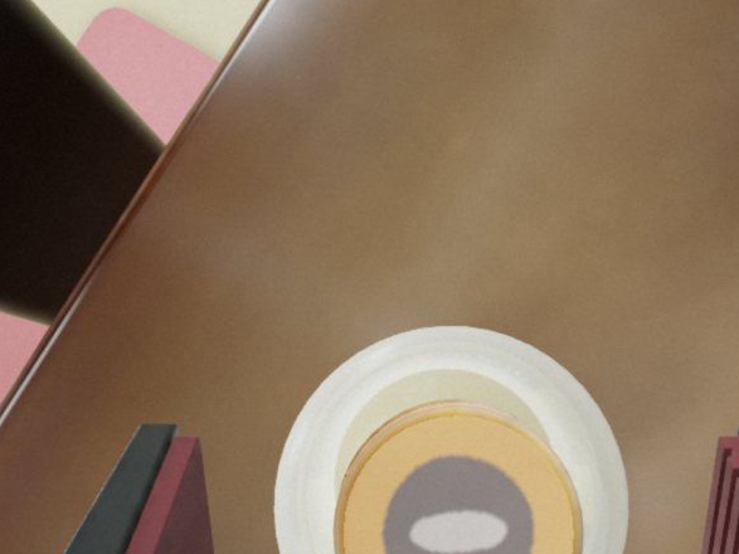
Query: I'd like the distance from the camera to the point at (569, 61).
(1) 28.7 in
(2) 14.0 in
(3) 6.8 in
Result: 2
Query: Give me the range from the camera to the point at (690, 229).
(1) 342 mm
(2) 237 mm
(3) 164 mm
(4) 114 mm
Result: 1
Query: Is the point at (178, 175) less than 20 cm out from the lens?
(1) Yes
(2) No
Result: 2
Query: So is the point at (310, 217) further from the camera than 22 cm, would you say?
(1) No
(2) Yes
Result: 2
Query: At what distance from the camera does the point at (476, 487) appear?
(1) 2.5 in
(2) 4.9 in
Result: 2
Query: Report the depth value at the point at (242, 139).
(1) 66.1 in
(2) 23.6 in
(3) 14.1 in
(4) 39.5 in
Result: 3
